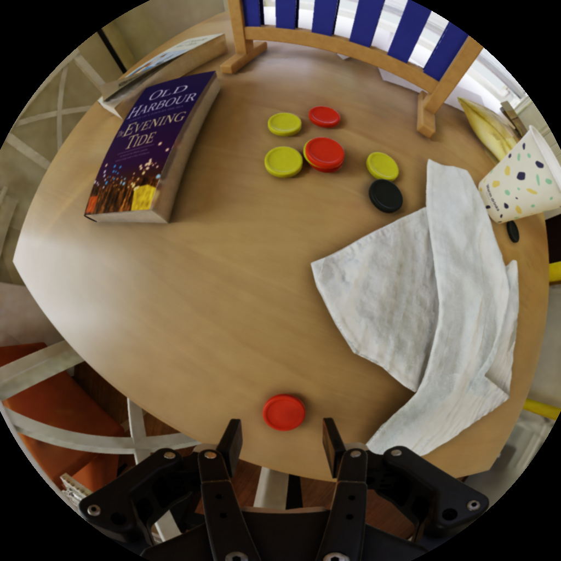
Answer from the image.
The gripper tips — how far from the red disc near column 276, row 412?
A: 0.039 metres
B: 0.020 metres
B
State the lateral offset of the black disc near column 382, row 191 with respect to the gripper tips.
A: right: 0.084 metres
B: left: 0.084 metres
A
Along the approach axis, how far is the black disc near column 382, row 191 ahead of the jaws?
0.020 metres
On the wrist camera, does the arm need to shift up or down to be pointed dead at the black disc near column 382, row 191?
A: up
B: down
A
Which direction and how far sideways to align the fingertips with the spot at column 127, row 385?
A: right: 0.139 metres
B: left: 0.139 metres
B
